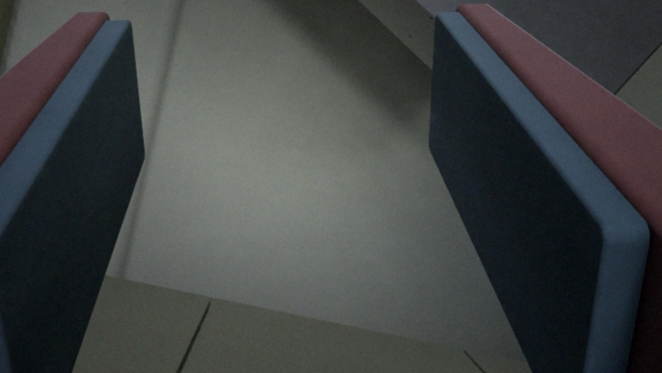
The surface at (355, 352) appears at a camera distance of 38in.
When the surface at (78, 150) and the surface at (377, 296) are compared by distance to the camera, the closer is the surface at (78, 150).
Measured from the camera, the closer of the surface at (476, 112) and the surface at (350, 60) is the surface at (476, 112).
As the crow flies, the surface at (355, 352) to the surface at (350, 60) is 18in.
